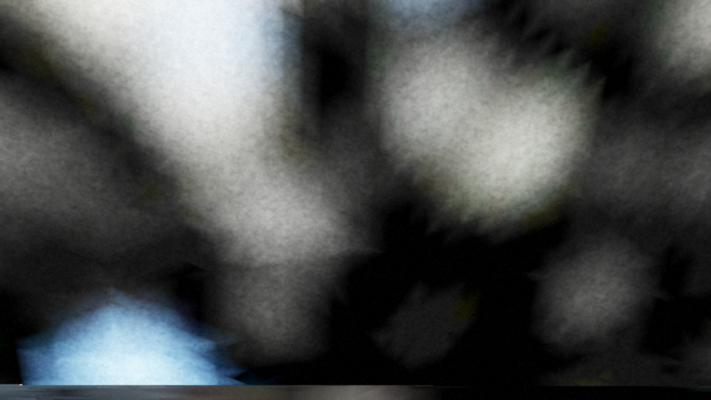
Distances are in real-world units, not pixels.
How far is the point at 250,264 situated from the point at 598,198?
33.0 centimetres

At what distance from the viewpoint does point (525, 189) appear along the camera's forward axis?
0.59m

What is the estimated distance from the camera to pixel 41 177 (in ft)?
1.85

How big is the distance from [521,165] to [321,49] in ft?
0.68

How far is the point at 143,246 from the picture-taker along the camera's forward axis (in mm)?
596

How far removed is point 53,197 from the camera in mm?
573

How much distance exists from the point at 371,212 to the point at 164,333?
0.779ft

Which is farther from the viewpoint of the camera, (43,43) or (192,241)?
(192,241)

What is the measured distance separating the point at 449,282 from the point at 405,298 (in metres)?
0.04

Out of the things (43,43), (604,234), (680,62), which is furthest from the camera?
(604,234)

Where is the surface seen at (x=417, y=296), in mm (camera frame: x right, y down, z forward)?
(61, 94, 634)

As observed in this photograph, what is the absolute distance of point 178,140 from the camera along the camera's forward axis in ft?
1.83

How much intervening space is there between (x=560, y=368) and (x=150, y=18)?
20.47 inches

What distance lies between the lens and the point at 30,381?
25.52 inches

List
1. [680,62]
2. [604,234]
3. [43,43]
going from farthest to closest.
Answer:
[604,234]
[680,62]
[43,43]

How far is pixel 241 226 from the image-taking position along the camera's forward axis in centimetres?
59.4

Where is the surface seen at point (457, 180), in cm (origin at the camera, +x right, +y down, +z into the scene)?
(9.2, -1.8, 58.7)

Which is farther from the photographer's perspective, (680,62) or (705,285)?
(705,285)

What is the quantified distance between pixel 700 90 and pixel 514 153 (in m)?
0.17

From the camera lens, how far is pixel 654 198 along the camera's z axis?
0.61 metres

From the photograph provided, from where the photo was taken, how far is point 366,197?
589 millimetres

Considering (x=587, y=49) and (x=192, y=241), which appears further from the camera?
(x=192, y=241)

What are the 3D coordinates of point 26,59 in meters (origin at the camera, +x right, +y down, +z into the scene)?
(-0.266, -0.113, 0.525)
